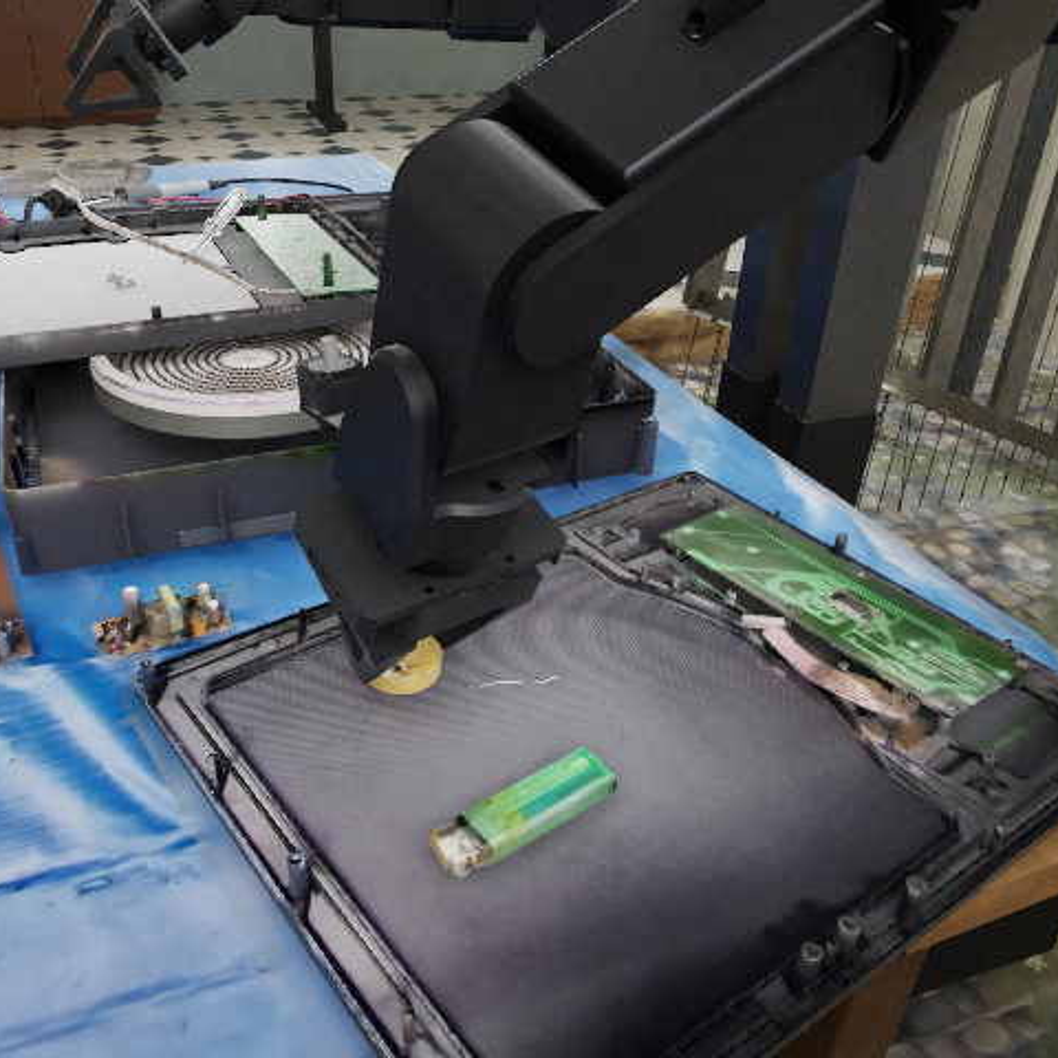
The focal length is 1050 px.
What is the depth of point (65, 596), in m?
0.582
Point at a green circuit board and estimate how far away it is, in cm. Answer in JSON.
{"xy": [303, 258], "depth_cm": 82.0}
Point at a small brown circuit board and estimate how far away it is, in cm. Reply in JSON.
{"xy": [175, 620], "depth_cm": 54.6}
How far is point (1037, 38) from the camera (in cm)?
36.7
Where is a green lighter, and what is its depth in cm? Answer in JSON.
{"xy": [543, 805], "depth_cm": 43.6}
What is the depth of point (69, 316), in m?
0.735
